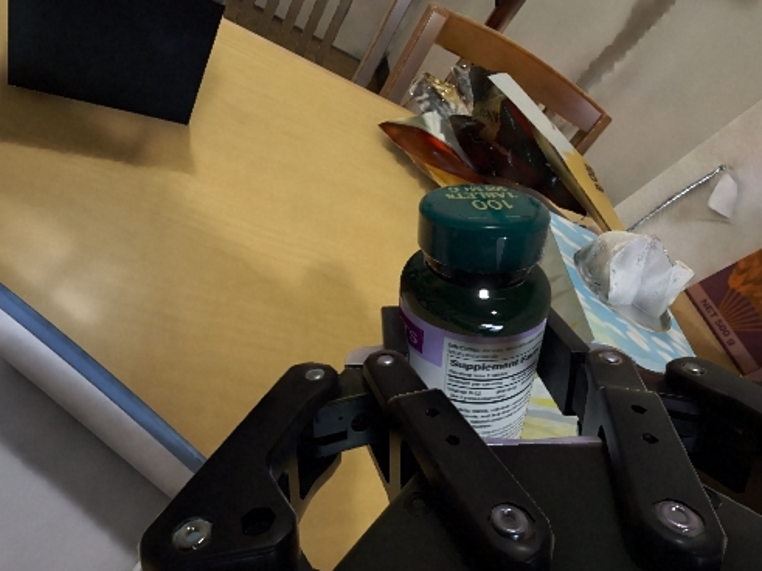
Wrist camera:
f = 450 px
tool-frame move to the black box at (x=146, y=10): Left: 19 cm / up: 15 cm / forward: 19 cm
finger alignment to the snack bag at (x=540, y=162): Right: 16 cm / up: 3 cm
